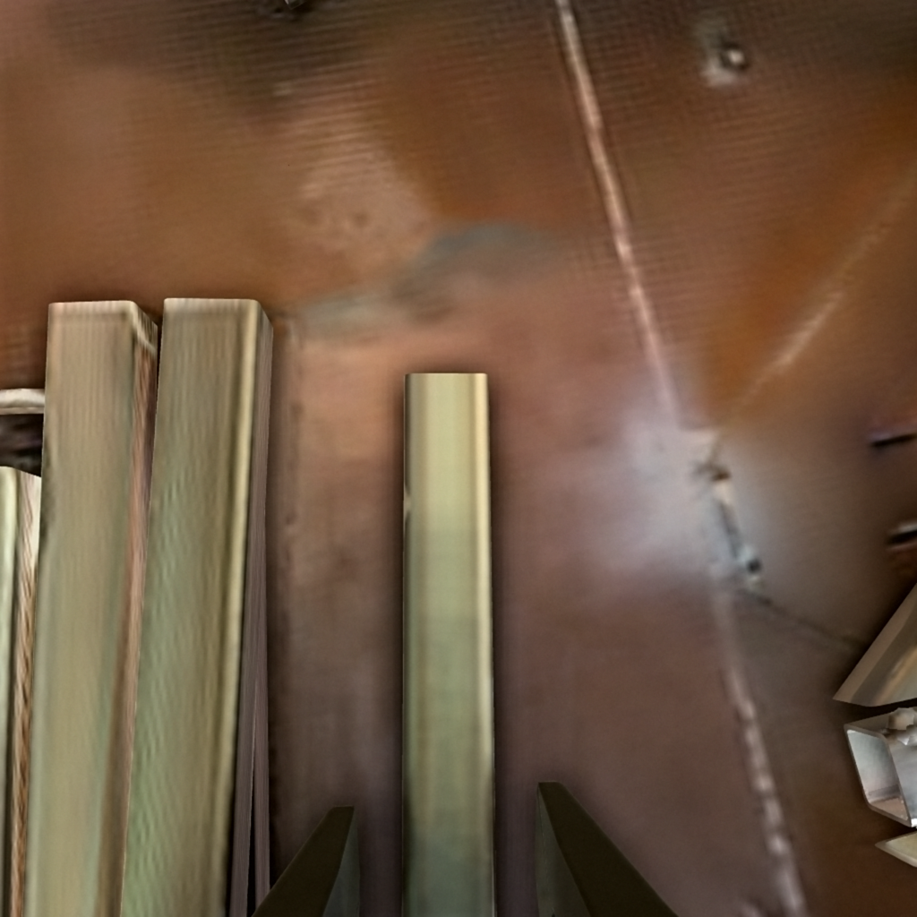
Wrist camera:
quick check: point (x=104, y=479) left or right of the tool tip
left

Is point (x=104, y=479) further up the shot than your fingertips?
yes

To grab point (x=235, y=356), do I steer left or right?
left

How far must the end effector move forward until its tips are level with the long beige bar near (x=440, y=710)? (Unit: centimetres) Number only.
0.7

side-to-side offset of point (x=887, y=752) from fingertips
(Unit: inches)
right 2.5

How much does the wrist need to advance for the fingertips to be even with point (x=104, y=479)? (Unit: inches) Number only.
0.9

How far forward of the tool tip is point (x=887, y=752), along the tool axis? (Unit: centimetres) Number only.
1.2

